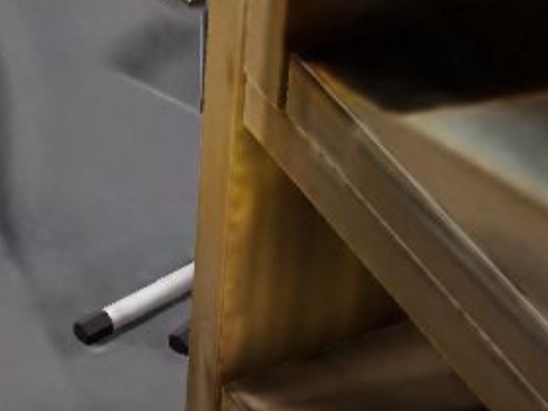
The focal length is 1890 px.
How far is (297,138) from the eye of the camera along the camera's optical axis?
1.049ft

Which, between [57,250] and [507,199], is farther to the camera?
[57,250]

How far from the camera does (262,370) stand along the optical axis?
38.7cm

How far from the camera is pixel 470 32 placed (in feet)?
1.05

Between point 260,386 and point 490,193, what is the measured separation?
107mm

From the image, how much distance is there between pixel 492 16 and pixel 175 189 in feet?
0.80

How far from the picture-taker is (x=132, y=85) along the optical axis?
59.0 cm

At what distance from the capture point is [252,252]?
1.187ft

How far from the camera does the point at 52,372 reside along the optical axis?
0.50 meters

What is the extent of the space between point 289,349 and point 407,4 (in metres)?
0.09

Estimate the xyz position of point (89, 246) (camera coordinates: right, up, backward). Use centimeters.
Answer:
(-5.3, -1.2, -53.8)

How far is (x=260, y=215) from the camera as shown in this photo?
0.36 m

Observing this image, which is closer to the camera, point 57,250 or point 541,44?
point 541,44

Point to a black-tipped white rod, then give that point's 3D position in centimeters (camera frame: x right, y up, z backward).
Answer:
(91,327), at (-4.9, -3.3, -51.3)

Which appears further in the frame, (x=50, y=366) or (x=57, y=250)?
(x=57, y=250)

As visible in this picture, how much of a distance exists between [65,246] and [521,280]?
27.9cm

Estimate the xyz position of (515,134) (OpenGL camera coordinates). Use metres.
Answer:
(0.038, 0.011, -0.300)

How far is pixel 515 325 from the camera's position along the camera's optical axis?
0.902 ft
